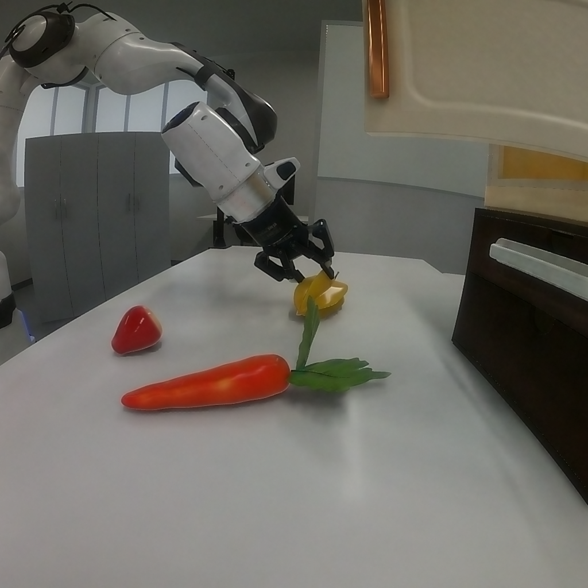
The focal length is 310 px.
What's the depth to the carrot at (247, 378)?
~27.4 centimeters.

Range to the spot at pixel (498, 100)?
~14.2 centimeters.

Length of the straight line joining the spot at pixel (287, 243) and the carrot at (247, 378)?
~26.0 centimeters.

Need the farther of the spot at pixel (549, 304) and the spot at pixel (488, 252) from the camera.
The spot at pixel (488, 252).

